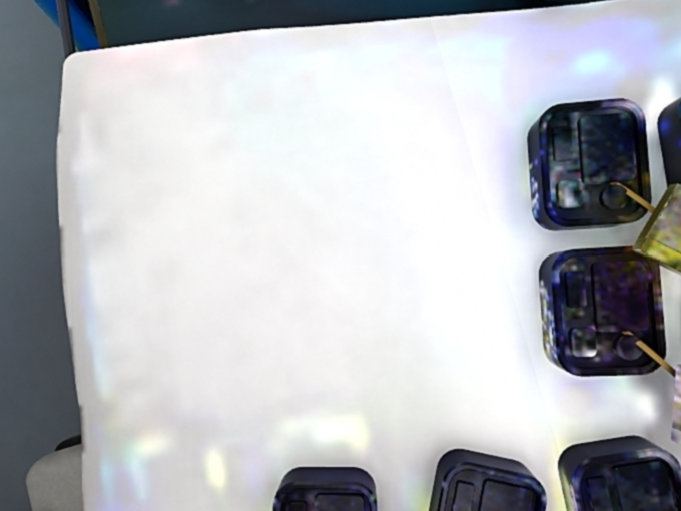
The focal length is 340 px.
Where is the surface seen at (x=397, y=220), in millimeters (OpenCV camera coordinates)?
(26, -14, 148)

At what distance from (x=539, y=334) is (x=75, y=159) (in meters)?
0.21

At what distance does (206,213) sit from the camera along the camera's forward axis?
0.15 m

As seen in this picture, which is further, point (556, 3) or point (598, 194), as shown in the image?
point (556, 3)

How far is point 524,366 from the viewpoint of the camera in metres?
0.14

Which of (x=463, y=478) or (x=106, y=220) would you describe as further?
(x=106, y=220)

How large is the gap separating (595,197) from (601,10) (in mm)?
84

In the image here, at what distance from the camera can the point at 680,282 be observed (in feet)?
0.43

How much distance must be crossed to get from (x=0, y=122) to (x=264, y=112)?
48.99 inches

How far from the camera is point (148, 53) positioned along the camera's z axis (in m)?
0.16

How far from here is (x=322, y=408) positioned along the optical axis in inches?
5.60

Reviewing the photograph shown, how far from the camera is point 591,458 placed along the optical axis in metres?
0.12

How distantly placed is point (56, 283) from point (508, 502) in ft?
3.76

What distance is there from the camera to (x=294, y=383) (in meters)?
0.14

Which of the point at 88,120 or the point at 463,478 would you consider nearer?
the point at 463,478

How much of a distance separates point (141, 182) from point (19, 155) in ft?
3.77

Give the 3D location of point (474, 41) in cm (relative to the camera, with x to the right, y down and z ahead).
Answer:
(6.0, -9.3, 15.3)

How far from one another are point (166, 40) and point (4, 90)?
1216 mm

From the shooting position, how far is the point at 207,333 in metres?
0.15

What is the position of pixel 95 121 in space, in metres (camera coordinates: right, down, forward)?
(-0.107, -0.058, 0.162)

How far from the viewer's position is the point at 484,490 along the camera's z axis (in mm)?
123
